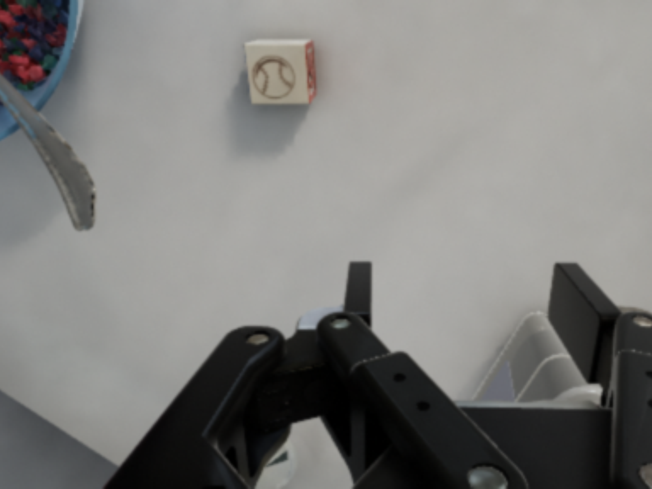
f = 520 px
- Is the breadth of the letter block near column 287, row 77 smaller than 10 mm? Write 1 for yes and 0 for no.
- 0
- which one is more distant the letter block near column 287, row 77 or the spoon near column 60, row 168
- The letter block.
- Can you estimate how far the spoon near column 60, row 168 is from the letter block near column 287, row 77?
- Around 0.111 m.
